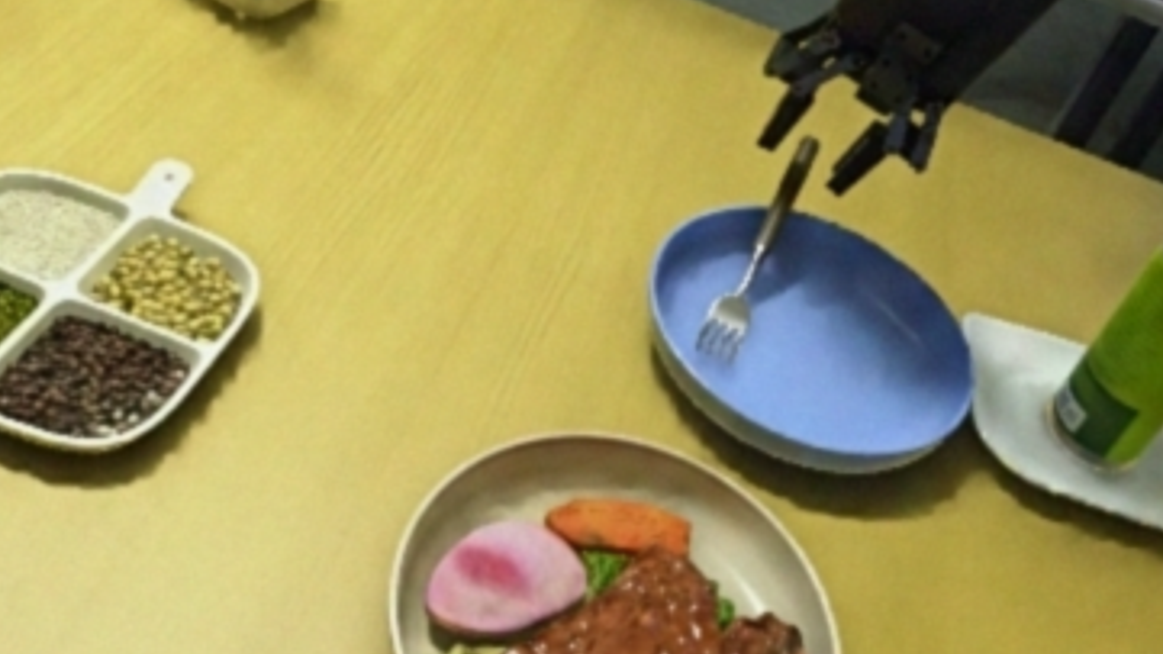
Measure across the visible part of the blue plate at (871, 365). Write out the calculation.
Real size ≈ 20.6 cm
Edges: (654, 264), (963, 418)
Size in the image = sqrt((963 - 654)^2 + (418 - 264)^2) = 345 px
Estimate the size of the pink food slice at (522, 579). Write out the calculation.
Real size ≈ 7.2 cm
Edges: (432, 579), (586, 579)
Size in the image = 586 - 432 = 154 px
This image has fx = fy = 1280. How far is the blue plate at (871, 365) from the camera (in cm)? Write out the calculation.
Depth = focal length * real size / size in the image = 1280 * 20.6 / 345 = 76.4 cm
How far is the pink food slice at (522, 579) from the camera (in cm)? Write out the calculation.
Depth = focal length * real size / size in the image = 1280 * 7.2 / 154 = 59.8 cm
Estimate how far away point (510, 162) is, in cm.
84.5
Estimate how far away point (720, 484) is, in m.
0.645
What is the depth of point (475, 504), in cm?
61.5
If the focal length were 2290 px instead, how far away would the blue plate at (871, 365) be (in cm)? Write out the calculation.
Depth = focal length * real size / size in the image = 2290 * 20.6 / 345 = 136.7 cm
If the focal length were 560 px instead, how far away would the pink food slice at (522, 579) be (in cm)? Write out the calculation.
Depth = focal length * real size / size in the image = 560 * 7.2 / 154 = 26.2 cm
